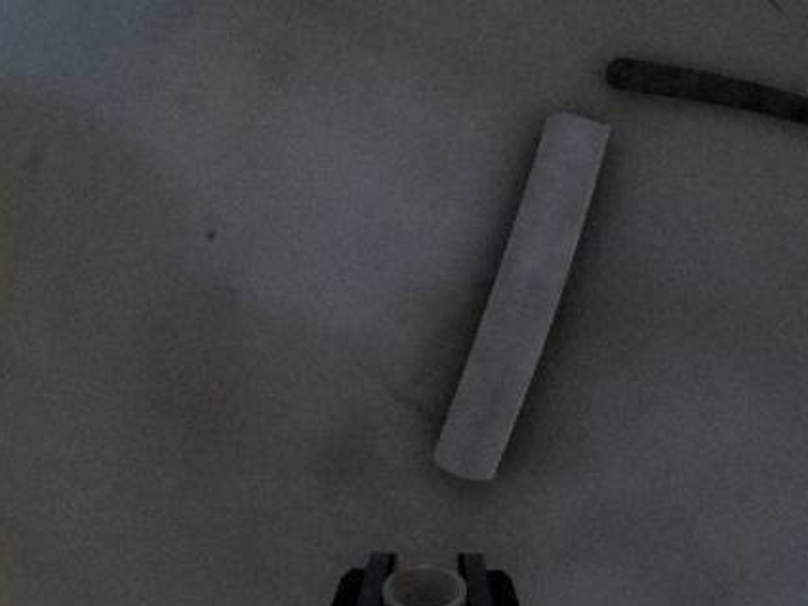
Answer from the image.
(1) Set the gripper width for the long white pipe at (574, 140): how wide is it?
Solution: 0.018 metres
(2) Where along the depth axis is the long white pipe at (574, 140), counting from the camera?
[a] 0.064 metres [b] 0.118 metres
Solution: [b]
